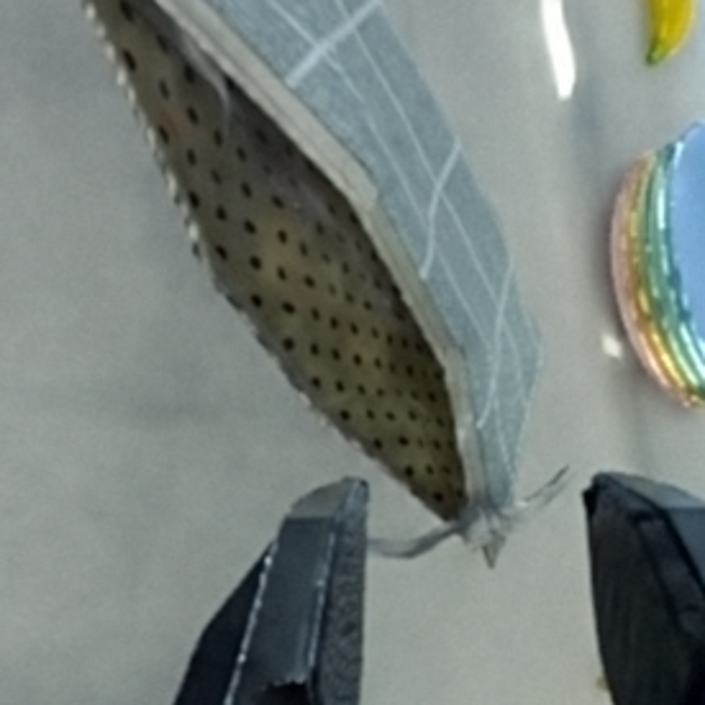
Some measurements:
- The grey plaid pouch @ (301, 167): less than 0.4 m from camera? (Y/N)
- Y
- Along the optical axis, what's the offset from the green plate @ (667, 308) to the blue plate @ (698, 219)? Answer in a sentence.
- The depth gap between the green plate @ (667, 308) and the farther blue plate @ (698, 219) is 0.064 m.
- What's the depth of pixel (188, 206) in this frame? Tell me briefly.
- Pixel (188, 206) is at a depth of 0.153 m.
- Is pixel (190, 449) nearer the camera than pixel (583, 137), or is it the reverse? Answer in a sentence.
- In the comparison between pixel (190, 449) and pixel (583, 137), the closer to the camera is pixel (190, 449).
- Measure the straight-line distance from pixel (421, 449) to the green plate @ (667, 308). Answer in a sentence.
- The segment joining pixel (421, 449) and the green plate @ (667, 308) has a length of 0.279 m.
